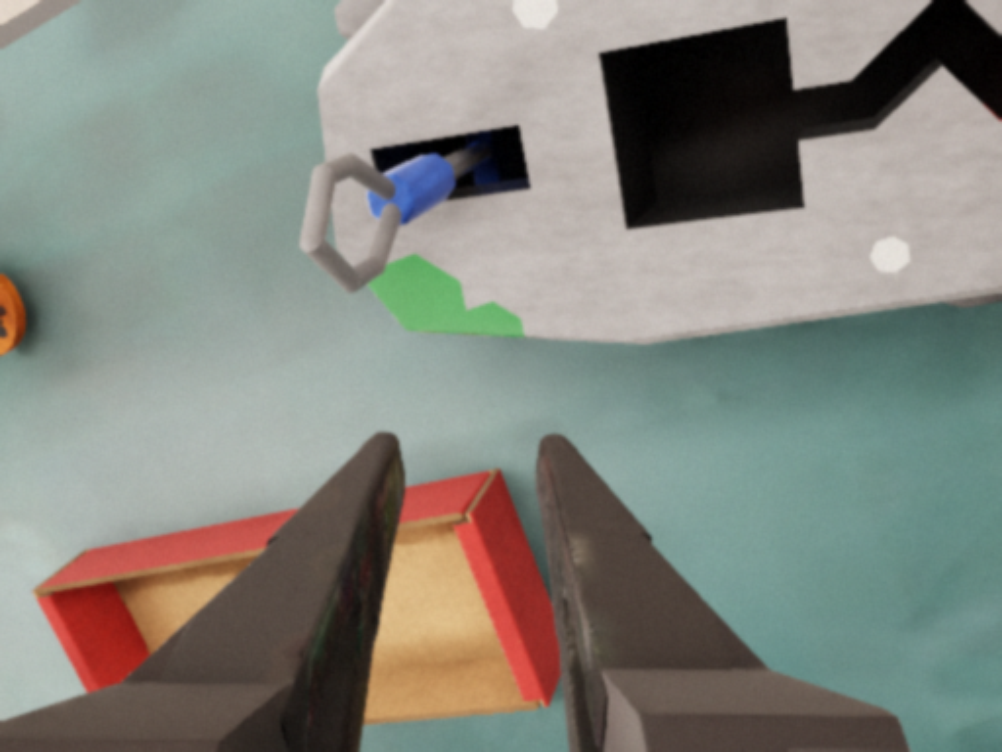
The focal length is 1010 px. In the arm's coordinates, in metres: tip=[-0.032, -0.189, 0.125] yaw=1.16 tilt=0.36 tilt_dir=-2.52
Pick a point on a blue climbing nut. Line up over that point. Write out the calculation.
Blue climbing nut: pixel (413, 188)
Going straight down, the gripper lands at: (580, 338)
Gap right in the image ≈ -0.027 m
Gap up in the image ≈ 0.039 m
Image right, in the arm's axes = (cos(yaw), sin(yaw)) = (cos(1.16), sin(1.16)) = (0.399, 0.917)
Image up, in the arm's axes = (-sin(yaw), cos(yaw)) = (-0.917, 0.399)
Move = gap right * image right + gap up * image up = -0.027 * (0.399, 0.917) + 0.039 * (-0.917, 0.399) = (-0.047, -0.009) m
Goal = tip + move = (-0.032, -0.189) + (-0.047, -0.009) = (-0.079, -0.198) m
Length of the move = sqrt((-0.047)^2 + (-0.009)^2) = 0.048 m
Lined up already (within 0.02 m)? 0.048 >= 0.02, so no
